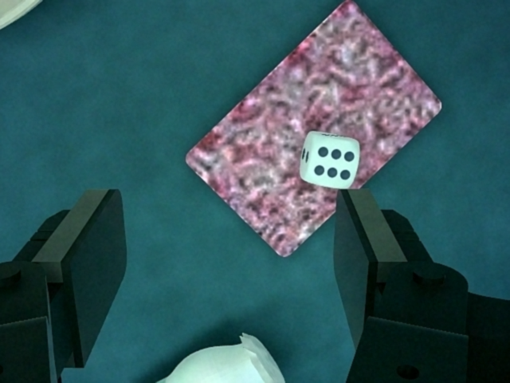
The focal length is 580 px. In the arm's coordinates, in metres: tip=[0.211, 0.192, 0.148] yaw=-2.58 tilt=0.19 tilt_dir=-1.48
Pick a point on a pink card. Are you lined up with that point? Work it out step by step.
Pink card: pixel (252, 144)
Spot straight below the gripper: (218, 169)
Offset right in the image: about 0.012 m
Offset up in the image: about 0.009 m
Image right, in the arm's axes = (cos(yaw), sin(yaw)) = (cos(-2.58), sin(-2.58)) = (-0.846, -0.533)
Image up, in the arm's axes = (-sin(yaw), cos(yaw)) = (0.533, -0.846)
Move = offset right * image right + offset up * image up = 0.012 * (-0.846, -0.533) + 0.009 * (0.533, -0.846) = (-0.005, -0.014) m
Goal = tip + move = (0.211, 0.192) + (-0.005, -0.014) = (0.206, 0.178) m
Distance to move = sqrt((-0.005)^2 + (-0.014)^2) = 0.015 m
Lined up (within 0.02 m)? 0.015 < 0.02, so yes
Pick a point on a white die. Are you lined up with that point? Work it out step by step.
White die: pixel (323, 150)
Spot straight below the gripper: (218, 169)
Offset right in the image: about 0.035 m
Offset up in the image: about 0.009 m
Image right, in the arm's axes = (cos(yaw), sin(yaw)) = (cos(-2.58), sin(-2.58)) = (-0.846, -0.533)
Image up, in the arm's axes = (-sin(yaw), cos(yaw)) = (0.533, -0.846)
Move = offset right * image right + offset up * image up = 0.035 * (-0.846, -0.533) + 0.009 * (0.533, -0.846) = (-0.025, -0.026) m
Goal = tip + move = (0.211, 0.192) + (-0.025, -0.026) = (0.186, 0.166) m
Distance to move = sqrt((-0.025)^2 + (-0.026)^2) = 0.036 m
Lined up (within 0.02 m)? 0.036 >= 0.02, so no
